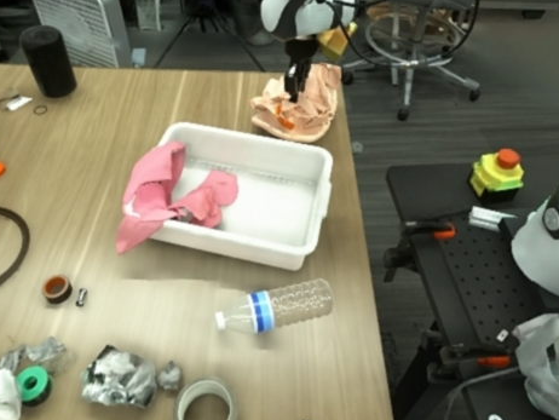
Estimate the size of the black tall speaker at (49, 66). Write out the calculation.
Actual span ≈ 18.3 cm
Opposite edges: (36, 26), (60, 97)
Span in the image = √((60 - 36)² + (97 - 26)²) = 75 px
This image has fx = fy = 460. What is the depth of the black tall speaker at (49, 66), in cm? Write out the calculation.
Distance = focal length · actual span / span in the image = 460 · 18.3 / 75 = 112.2 cm
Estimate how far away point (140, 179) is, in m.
0.874
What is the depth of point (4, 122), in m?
1.143
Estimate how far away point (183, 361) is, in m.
0.741
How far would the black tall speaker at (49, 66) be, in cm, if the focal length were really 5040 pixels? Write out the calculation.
Distance = focal length · actual span / span in the image = 5040 · 18.3 / 75 = 1229.8 cm
